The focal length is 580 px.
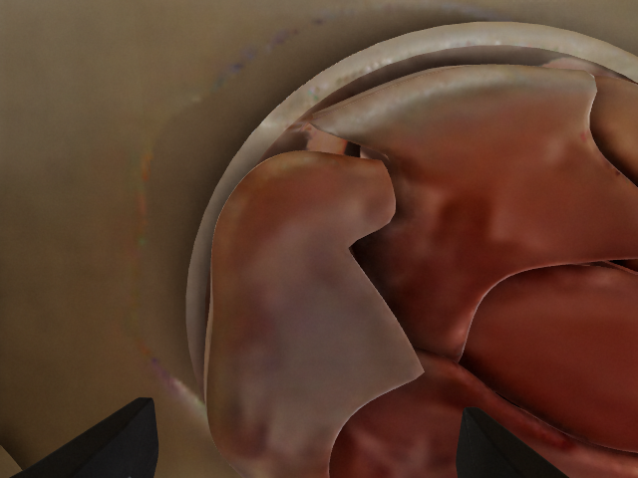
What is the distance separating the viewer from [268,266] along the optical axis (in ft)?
0.422

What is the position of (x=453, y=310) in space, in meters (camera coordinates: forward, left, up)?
(0.142, -0.033, -0.017)

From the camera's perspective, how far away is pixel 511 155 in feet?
0.418

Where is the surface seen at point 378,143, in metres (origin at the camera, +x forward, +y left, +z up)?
(0.128, -0.013, 0.021)

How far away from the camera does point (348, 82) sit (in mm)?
131

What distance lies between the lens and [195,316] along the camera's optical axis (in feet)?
0.488

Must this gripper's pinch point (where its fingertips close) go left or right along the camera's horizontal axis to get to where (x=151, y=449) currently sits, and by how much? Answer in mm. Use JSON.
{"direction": "left", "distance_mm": 30}

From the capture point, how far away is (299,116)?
0.133 metres

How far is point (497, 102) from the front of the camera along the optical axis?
0.123 m

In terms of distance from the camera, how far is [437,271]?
0.139 m

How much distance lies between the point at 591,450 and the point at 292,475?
3.05 inches

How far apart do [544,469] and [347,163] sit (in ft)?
0.224

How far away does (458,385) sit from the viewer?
0.473ft

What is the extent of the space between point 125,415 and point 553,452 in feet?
0.353

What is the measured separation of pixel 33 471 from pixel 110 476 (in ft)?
0.048

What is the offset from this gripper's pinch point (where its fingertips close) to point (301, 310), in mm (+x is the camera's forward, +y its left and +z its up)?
(17, 2, 21)

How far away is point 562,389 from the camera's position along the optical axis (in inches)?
5.80

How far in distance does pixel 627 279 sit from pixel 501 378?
0.039m

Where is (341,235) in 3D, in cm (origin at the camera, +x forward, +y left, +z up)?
(12.6, -0.5, 0.1)

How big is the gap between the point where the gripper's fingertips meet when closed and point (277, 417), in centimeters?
2.5

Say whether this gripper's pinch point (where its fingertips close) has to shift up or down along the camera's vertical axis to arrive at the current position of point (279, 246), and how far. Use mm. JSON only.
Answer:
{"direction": "up", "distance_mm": 35}
